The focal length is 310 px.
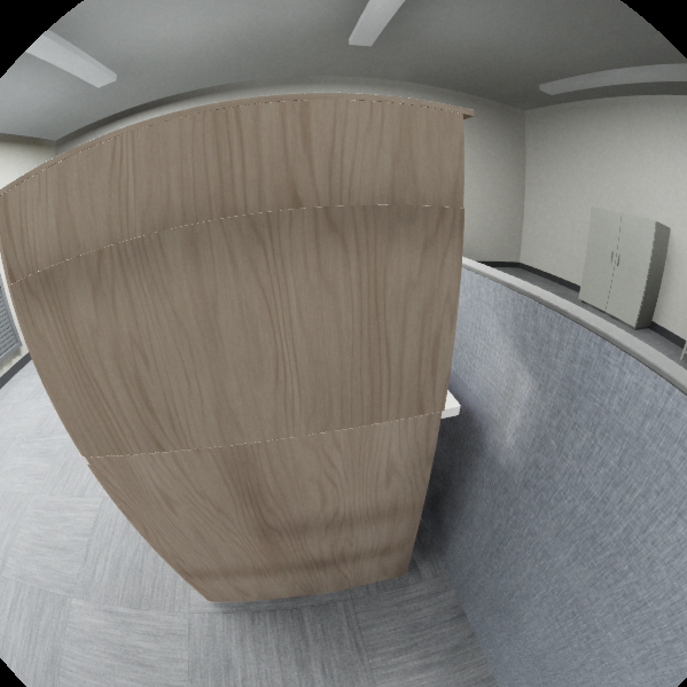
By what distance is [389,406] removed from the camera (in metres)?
0.440

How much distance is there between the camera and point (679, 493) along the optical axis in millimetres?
151

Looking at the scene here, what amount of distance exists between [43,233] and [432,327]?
522 mm

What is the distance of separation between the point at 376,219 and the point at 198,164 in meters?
0.202

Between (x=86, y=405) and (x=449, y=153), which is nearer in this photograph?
(x=449, y=153)

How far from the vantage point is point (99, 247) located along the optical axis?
0.274m

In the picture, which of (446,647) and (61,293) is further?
(446,647)

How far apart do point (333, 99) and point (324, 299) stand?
230 millimetres

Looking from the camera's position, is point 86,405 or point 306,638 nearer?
point 86,405

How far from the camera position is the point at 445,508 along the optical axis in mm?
735

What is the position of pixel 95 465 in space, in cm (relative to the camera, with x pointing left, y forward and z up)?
(42.0, 38.4, -19.3)

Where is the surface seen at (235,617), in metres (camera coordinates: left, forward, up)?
(0.318, 0.611, -0.769)

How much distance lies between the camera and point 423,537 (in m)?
0.856

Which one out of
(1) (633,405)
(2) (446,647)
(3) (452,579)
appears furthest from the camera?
(3) (452,579)

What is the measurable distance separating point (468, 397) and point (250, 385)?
43.5 cm

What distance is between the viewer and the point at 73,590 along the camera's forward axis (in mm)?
553

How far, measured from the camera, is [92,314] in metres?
0.299

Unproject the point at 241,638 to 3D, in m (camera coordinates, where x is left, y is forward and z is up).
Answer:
(0.291, 0.553, -0.795)

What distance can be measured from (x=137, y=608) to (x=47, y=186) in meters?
1.105

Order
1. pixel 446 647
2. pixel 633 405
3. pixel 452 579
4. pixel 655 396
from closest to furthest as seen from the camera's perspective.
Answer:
1. pixel 655 396
2. pixel 633 405
3. pixel 446 647
4. pixel 452 579

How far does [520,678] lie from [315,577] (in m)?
0.575

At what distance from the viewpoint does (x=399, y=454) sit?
48.9 cm

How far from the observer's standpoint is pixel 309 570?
2.036ft
